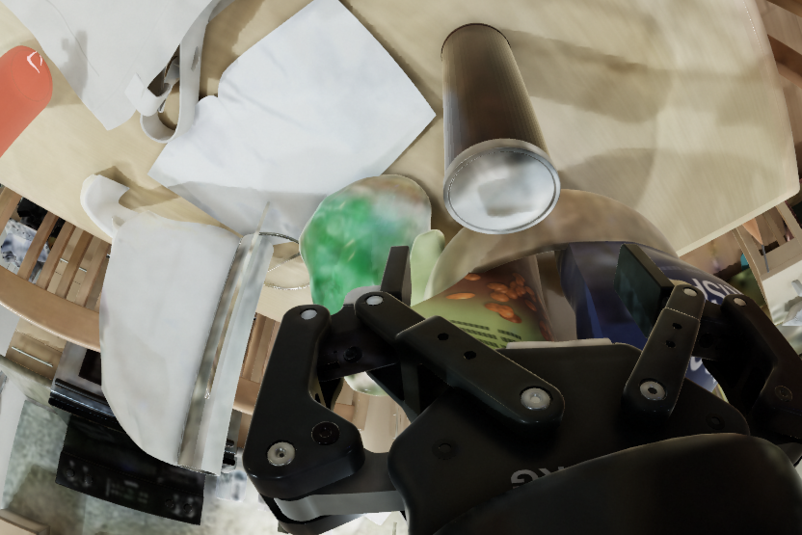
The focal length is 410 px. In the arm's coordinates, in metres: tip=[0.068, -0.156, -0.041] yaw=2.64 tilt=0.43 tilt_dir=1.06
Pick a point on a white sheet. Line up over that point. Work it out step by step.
White sheet: at (320, 90)
Where the gripper would land: (504, 198)
Offset right in the picture ≈ -0.131 m
Offset up in the picture ≈ -0.021 m (as if seen from straight overhead; perspective puts the point's pixel above the landing spot)
Picture right, in the arm's axes = (cos(yaw), sin(yaw)) = (cos(2.64), sin(2.64)) = (-0.877, 0.481)
Picture up, in the arm's axes = (-sin(yaw), cos(yaw)) = (-0.481, -0.877)
Move = offset right * picture right + offset up * picture up = -0.131 * (-0.877, 0.481) + (-0.021) * (-0.481, -0.877) = (0.125, -0.045) m
Target = tip + move = (0.068, -0.156) + (0.125, -0.045) = (0.193, -0.201) m
Distance to move = sqrt(0.125^2 + (-0.045)^2) = 0.133 m
Lined up before moving (within 0.02 m)? 0.133 >= 0.02, so no
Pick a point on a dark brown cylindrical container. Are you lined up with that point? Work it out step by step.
Dark brown cylindrical container: at (469, 89)
Where the gripper would land: (504, 198)
Offset right in the picture ≈ -0.014 m
Offset up in the picture ≈ 0.027 m
Picture right, in the arm's axes = (cos(yaw), sin(yaw)) = (cos(2.64), sin(2.64)) = (-0.877, 0.481)
Picture up, in the arm's axes = (-sin(yaw), cos(yaw)) = (-0.481, -0.877)
Move = offset right * picture right + offset up * picture up = -0.014 * (-0.877, 0.481) + 0.027 * (-0.481, -0.877) = (-0.001, -0.030) m
Target = tip + move = (0.068, -0.156) + (-0.001, -0.030) = (0.067, -0.186) m
Distance to move = sqrt((-0.001)^2 + (-0.030)^2) = 0.030 m
Lined up (within 0.02 m)? 0.030 >= 0.02, so no
